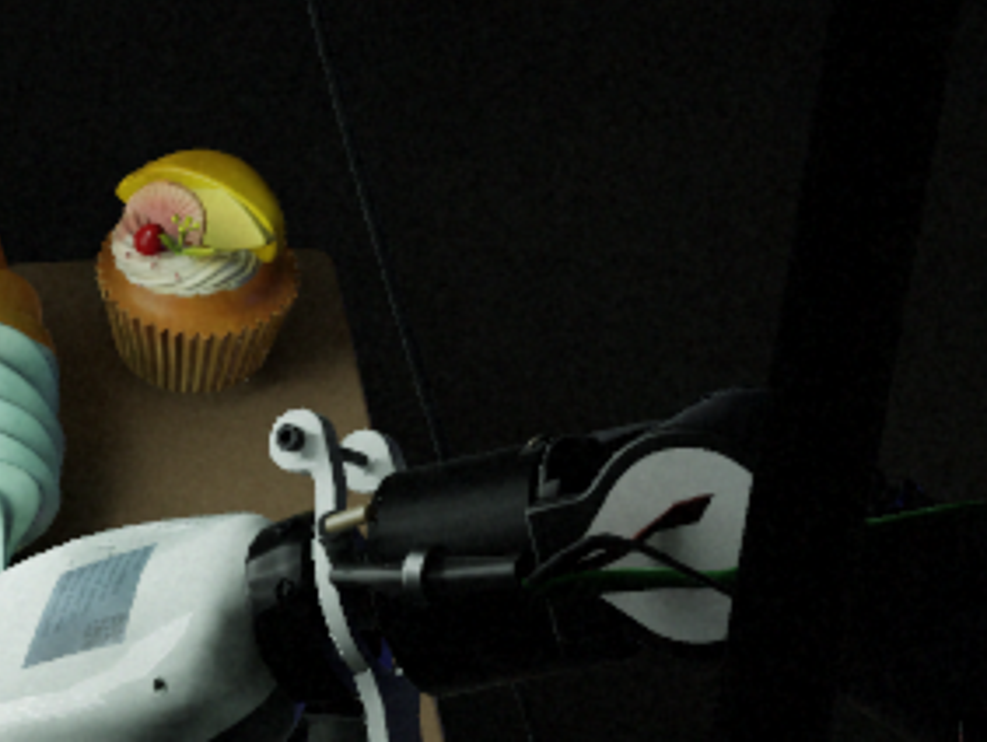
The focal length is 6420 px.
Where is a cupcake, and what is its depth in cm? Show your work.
Position in the image: (194, 229)
Endpoints: (161, 158), (233, 387)
Span in the image = √((233 − 161)² + (387 − 158)²) = 240 px
Real span ≈ 8.1 cm
Distance = focal length × real span ÷ span in the image = 6420 × 8.1 ÷ 240 = 216.7 cm
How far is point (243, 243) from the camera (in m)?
2.09
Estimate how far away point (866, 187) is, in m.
1.10
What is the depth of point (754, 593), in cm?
117.2
